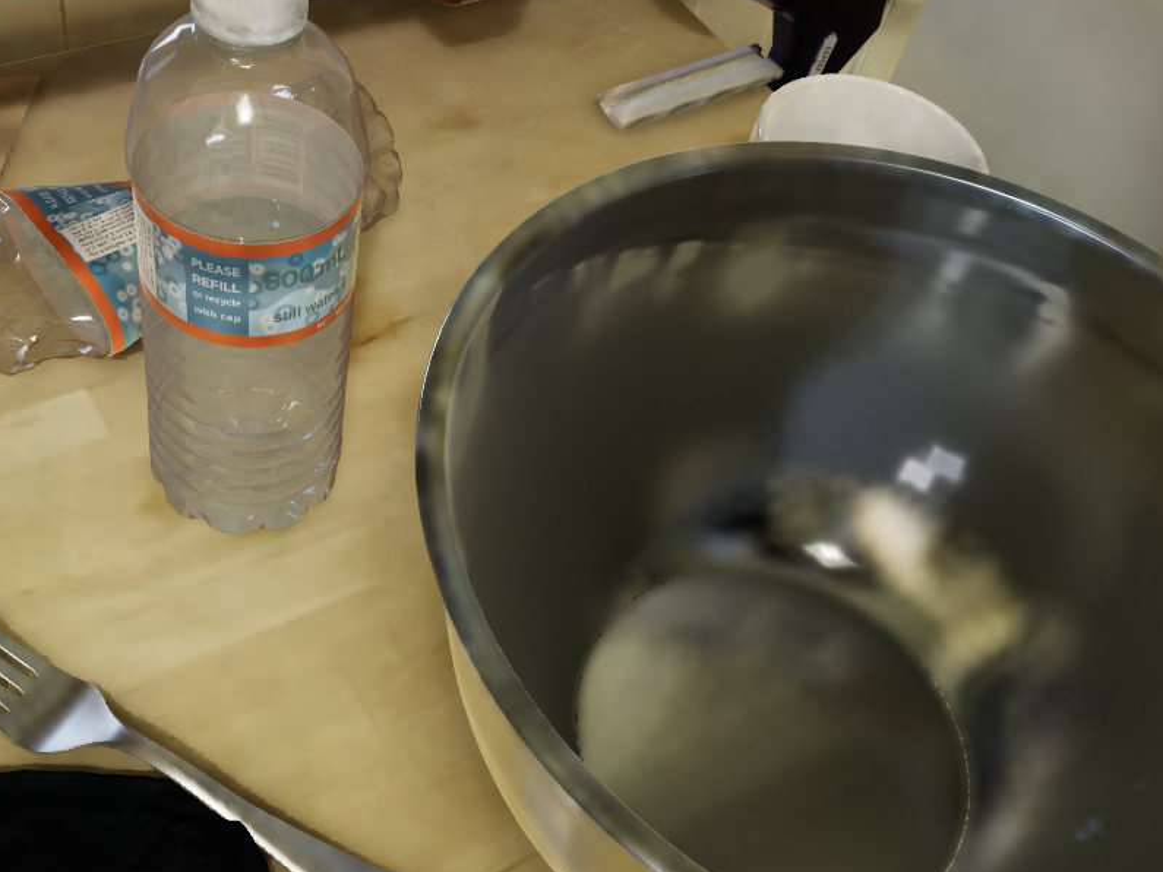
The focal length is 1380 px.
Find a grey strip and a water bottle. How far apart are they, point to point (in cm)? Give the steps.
Grey strip: pixel (628, 109), depth ≈ 62.9 cm
Water bottle: pixel (233, 209), depth ≈ 34.6 cm
Difference in the image plane ≈ 15.9 cm
Depth difference = 62.9 - 34.6 = 28.3 cm
Total distance = √(difference in the image plane² + depth difference²) = √(15.9² + 28.3²) = 32.5 cm
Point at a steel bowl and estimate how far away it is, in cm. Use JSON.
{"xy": [843, 525], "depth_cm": 48.1}
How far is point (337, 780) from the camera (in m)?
0.41
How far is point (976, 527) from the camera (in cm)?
46.5
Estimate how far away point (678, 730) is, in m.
0.44
